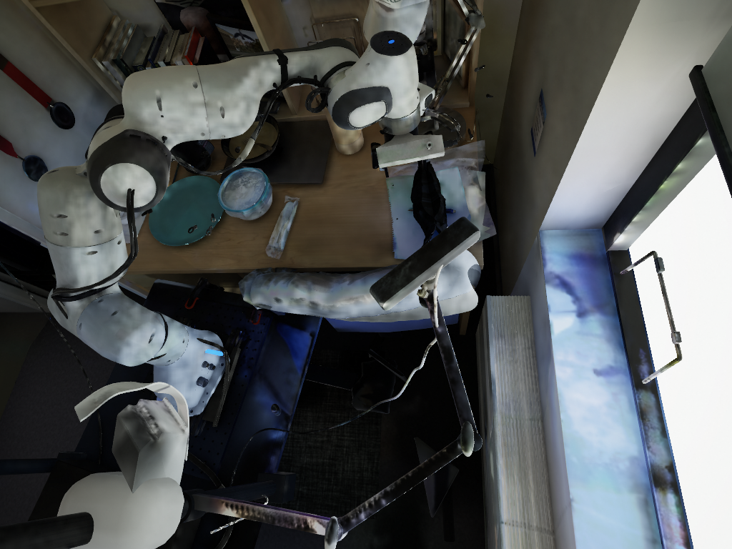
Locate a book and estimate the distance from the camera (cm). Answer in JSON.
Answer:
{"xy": [128, 32], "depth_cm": 132.4}

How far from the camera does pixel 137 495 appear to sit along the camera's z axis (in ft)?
1.484

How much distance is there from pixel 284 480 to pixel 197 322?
50.0 cm

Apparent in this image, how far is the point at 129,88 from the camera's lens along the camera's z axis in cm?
56.8

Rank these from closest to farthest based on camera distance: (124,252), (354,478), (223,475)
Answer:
(124,252), (223,475), (354,478)

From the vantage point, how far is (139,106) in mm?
570

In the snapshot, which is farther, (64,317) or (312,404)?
(312,404)

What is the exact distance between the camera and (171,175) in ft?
4.573

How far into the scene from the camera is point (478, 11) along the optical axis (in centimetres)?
89.8

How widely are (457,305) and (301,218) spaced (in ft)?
1.774

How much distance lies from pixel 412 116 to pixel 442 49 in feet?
2.487

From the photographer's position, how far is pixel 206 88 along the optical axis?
0.591m

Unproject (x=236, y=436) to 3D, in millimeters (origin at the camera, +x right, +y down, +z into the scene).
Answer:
(-327, 410, 1009)

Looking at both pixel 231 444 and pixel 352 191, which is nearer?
pixel 231 444

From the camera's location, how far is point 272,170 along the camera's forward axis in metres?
1.300

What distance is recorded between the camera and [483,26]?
94.2cm

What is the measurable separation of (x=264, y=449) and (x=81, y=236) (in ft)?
2.099

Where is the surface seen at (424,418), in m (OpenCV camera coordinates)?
(0.241, 0.595, 1.648)
